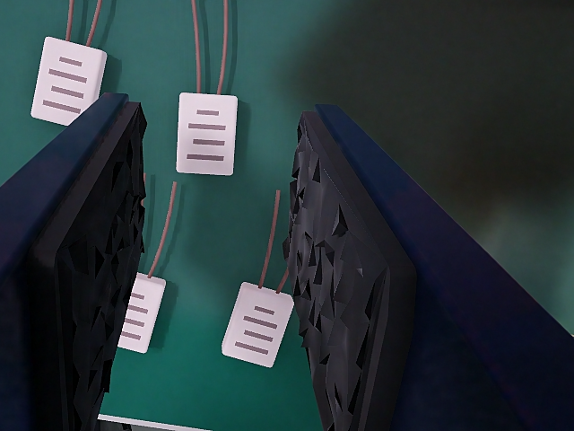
In the gripper's forward direction, the gap from the tips to pixel (39, 71) measures 2.0 centimetres.
The gripper, to aim squarely at pixel (39, 71), must move in the image up.
In the eye-in-hand camera, the up/down gap between the gripper's aim and pixel (215, 141) is 0.2 centimetres up.
The Euclidean distance from the gripper fingertips to pixel (268, 345) is 3.9 centimetres.
To be in line with pixel (39, 71), the fingertips should slide 3.2 centimetres left.
Measured along the approach axis, the fingertips are short of pixel (215, 141) by 1.7 centimetres.
